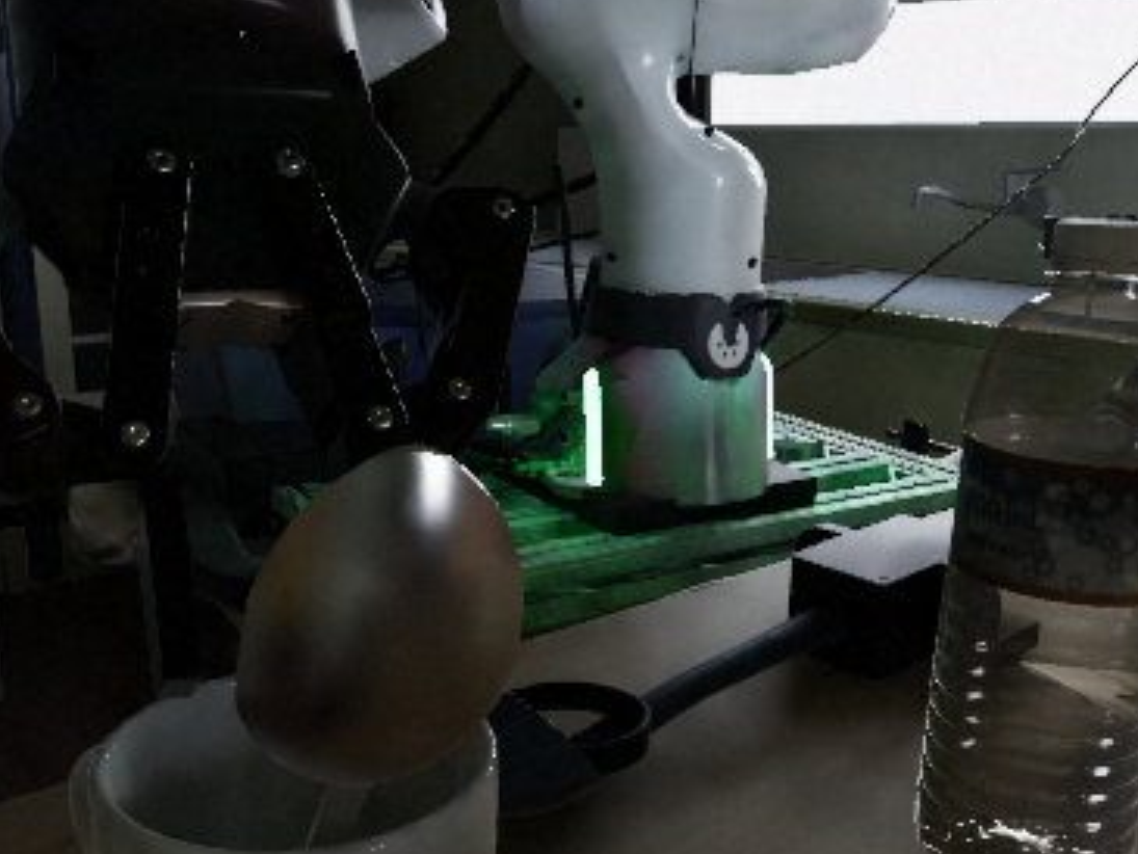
the metal spoon at (350, 659) camera depth:
168 mm
width of the metal spoon at (350, 659):
50 mm
real distance the clear plastic water bottle at (1089, 456) to the metal spoon at (350, 659):
235 mm
the clear plastic water bottle at (1089, 456) or the black block at (874, 599) farther away:
the black block
